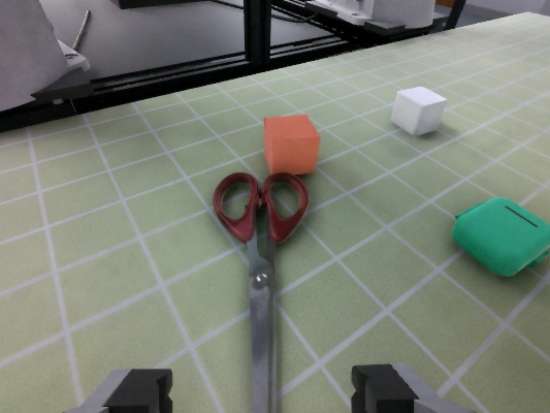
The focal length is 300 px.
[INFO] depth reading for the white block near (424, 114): 265 millimeters
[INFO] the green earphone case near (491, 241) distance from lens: 170 millimeters
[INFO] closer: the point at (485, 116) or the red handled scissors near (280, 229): the red handled scissors near (280, 229)
